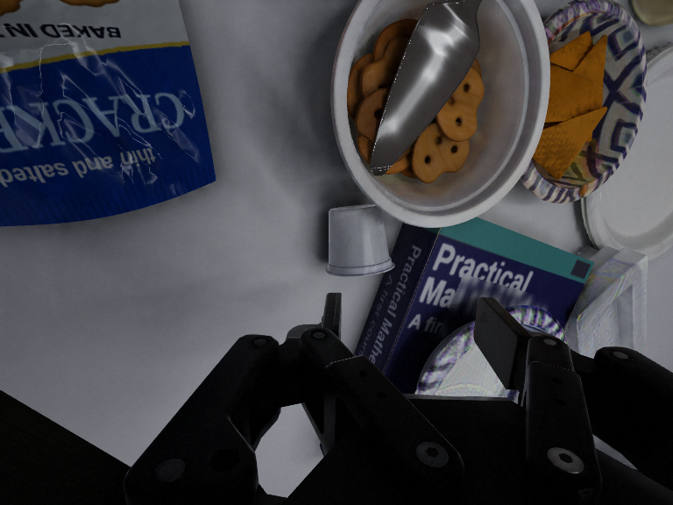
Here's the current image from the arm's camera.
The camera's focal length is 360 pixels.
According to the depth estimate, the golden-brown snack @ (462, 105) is 25.3 centimeters from the camera.
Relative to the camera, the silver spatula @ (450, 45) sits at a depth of 22.5 centimeters.
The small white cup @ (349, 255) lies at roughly 24.5 centimeters from the camera.
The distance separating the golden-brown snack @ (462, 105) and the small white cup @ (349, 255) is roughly 13.1 centimeters.
